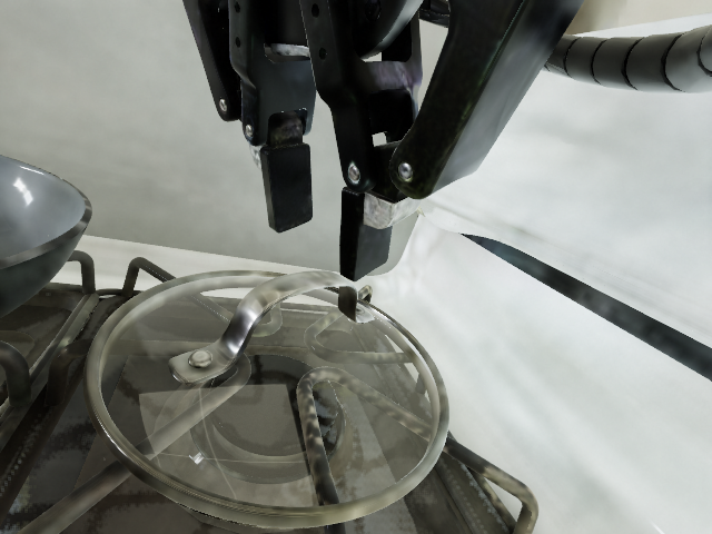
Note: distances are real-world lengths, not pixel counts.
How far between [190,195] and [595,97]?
0.34 meters

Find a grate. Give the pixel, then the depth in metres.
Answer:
[518,490], 0.152 metres

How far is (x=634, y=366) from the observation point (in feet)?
0.64

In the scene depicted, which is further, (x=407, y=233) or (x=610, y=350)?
(x=407, y=233)

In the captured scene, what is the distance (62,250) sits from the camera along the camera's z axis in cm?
14.0

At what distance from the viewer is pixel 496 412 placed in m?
0.24

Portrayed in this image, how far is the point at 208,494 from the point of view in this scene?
95 millimetres

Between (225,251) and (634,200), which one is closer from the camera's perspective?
(634,200)

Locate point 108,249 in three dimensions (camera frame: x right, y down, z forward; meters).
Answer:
(-0.210, -0.015, 0.281)

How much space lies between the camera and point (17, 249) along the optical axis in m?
0.18

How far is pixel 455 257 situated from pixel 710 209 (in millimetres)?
196

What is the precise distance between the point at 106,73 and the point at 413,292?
0.35m

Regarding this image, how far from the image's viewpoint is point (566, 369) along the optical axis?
21.9 cm

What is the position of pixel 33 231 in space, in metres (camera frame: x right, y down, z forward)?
(-0.185, -0.020, 0.190)

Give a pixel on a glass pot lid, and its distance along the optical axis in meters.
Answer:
(181, 395), 0.120 meters

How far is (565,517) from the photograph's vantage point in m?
0.18

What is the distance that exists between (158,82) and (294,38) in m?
0.26

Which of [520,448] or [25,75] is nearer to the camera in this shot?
[520,448]

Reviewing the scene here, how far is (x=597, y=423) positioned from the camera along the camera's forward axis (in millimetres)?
198
